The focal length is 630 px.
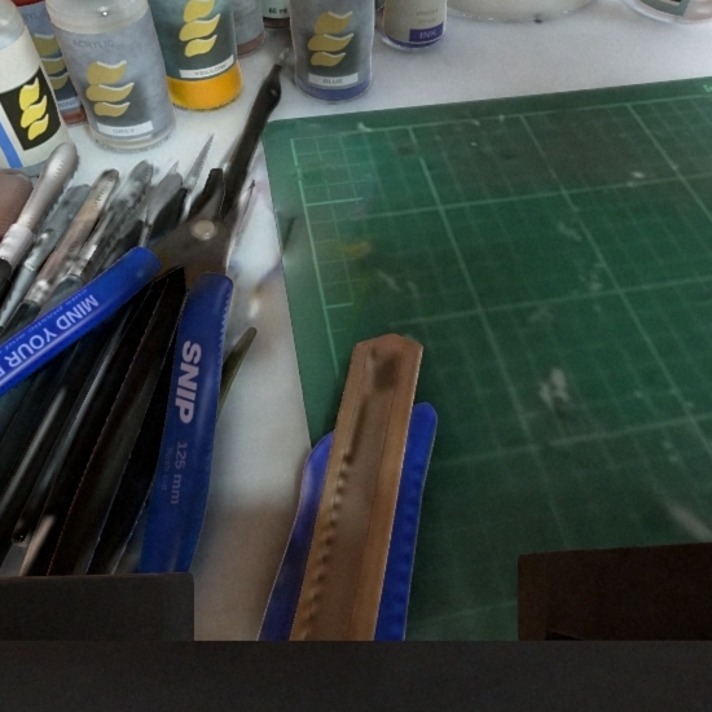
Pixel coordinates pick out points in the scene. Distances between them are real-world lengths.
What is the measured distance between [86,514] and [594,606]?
5.01 inches

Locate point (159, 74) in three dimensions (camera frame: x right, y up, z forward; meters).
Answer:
(-0.075, 0.108, 0.237)

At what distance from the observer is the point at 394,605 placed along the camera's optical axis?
14.4 cm

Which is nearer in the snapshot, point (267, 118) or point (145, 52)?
point (145, 52)

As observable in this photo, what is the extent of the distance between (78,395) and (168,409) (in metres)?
0.031

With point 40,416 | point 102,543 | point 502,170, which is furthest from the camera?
point 502,170

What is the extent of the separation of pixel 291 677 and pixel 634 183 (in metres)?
0.260

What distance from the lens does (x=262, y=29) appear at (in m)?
0.293

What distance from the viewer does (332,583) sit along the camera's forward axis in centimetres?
14.4

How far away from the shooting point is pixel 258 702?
24mm

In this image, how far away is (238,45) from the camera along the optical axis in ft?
0.942

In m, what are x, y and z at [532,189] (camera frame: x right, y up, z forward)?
(0.069, 0.065, 0.242)

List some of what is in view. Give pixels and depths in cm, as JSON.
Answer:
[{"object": "black brush", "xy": [77, 549], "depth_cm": 15.4}, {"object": "blue paint bottle", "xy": [330, 22], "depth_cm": 24.3}, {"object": "blue handled nippers", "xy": [109, 290], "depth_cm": 19.3}, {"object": "light grey paint bottle", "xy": [114, 71], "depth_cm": 22.3}]

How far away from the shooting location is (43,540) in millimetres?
161

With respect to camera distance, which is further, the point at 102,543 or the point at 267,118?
the point at 267,118

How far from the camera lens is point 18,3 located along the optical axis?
0.218 m

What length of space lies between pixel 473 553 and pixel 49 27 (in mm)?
233

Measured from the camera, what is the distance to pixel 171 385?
181 millimetres
